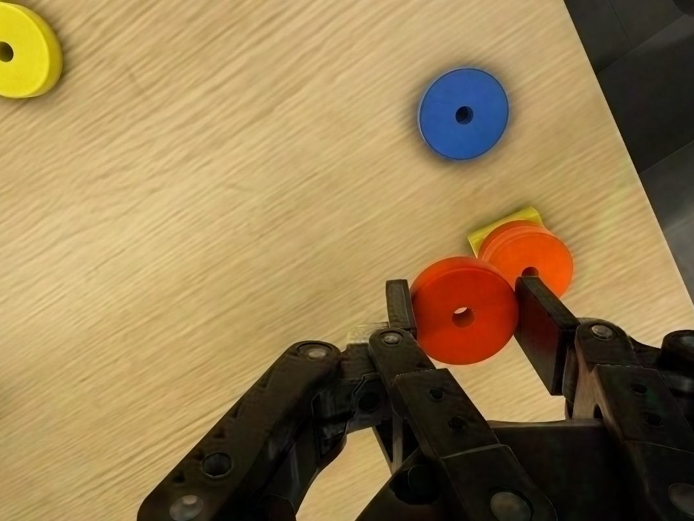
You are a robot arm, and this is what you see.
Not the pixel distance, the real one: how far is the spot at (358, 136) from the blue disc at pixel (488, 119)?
5.6 cm

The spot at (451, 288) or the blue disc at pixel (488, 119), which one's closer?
the spot at (451, 288)

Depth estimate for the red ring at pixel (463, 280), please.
15.7 cm

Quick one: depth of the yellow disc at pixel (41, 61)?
20.1 cm

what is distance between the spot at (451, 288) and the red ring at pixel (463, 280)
0.4 cm

